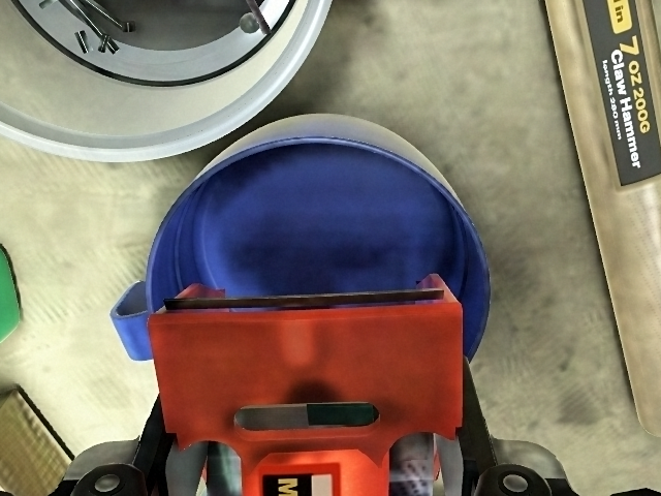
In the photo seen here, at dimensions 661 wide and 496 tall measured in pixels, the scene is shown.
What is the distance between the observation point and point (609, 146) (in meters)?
0.211

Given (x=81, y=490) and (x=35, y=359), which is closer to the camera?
(x=81, y=490)

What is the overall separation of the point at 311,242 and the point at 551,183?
0.090 metres

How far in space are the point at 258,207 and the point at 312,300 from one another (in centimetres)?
13.2

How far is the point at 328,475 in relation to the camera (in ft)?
0.428

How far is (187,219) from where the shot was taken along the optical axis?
23.1 centimetres

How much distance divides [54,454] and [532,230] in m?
0.217

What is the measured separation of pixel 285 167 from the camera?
0.777 feet

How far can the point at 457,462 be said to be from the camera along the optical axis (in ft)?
0.405

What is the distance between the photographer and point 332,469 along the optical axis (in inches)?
5.10

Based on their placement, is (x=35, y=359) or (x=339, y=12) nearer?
(x=339, y=12)

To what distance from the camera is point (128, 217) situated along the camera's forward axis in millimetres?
249

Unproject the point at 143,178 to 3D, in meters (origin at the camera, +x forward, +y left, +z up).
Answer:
(0.243, 0.067, 0.025)

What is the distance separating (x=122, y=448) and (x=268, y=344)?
36 mm

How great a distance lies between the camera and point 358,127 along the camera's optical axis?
203mm

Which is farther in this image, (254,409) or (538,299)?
(538,299)

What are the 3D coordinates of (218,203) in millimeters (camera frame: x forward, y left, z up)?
(243, 40, 16)
